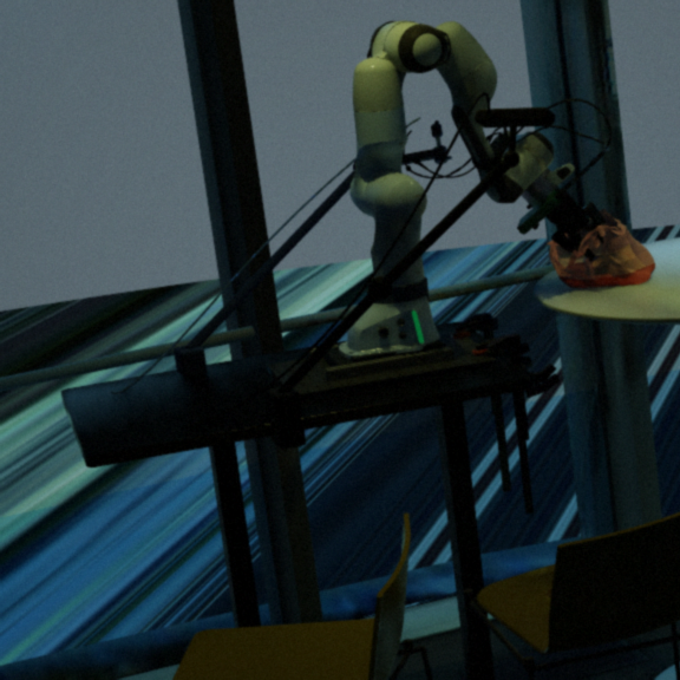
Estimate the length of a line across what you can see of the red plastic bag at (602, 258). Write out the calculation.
Physical size ≈ 19.2 cm
Edge pixels: (564, 282), (635, 238)
Apparent size = √((635 − 564)² + (282 − 238)²) = 84 px
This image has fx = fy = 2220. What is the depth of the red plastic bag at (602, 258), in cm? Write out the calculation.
Distance from the camera = focal length × physical size / apparent size = 2220 × 19.2 / 84 = 507.4 cm
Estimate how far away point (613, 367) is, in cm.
617.4
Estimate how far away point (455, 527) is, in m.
5.046
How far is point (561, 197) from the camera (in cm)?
500.8
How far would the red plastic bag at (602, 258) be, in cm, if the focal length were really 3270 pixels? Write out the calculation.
Distance from the camera = focal length × physical size / apparent size = 3270 × 19.2 / 84 = 747.4 cm
